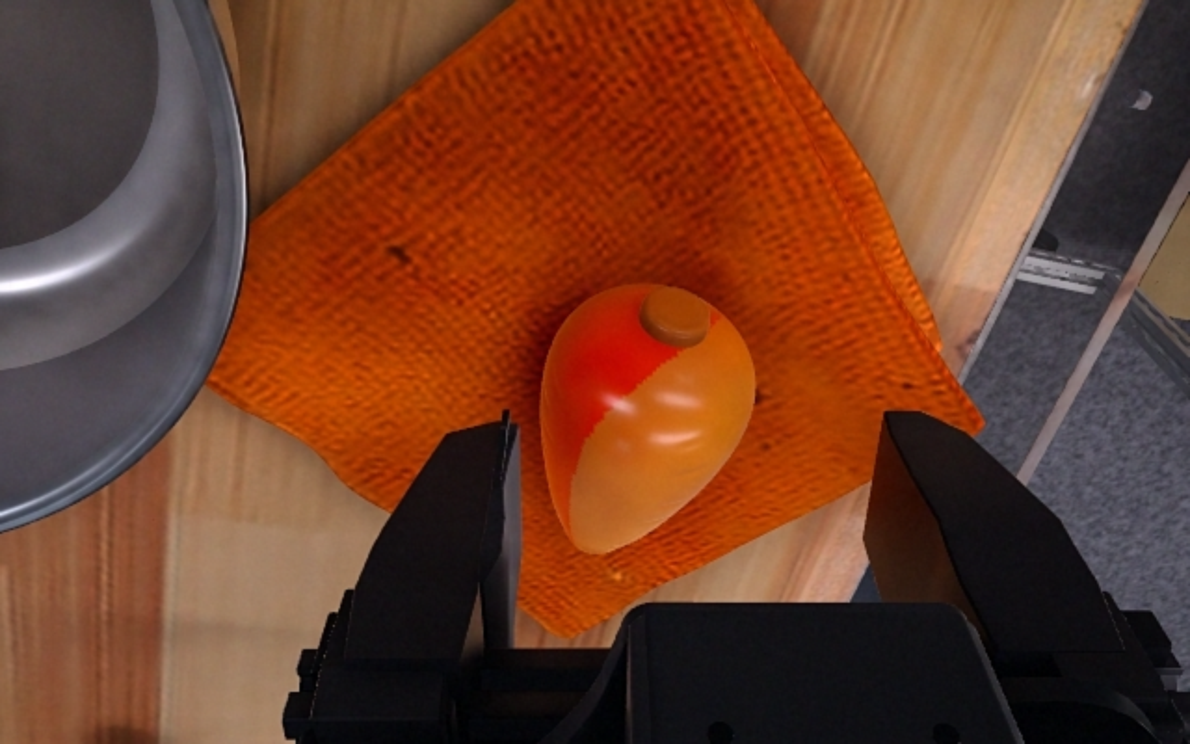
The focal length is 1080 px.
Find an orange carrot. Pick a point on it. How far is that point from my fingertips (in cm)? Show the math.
Where the fingertips would meet: at (694, 484), depth ≈ 15.9 cm
Orange carrot: at (625, 406), depth ≈ 15.2 cm
Forward = object depth − fingertip depth = 15.2 − 15.9 = -0.7 cm
Right of the fingertips ≈ -1.0 cm
Down from the fingertips ≈ -1.2 cm
Straight-line distance = √(forward² + right² + down²) = √((-0.7)² + (-1.0)² + (-1.2)²) = 1.7 cm
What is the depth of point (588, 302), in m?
0.164
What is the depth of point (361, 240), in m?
0.169
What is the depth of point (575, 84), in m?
0.157
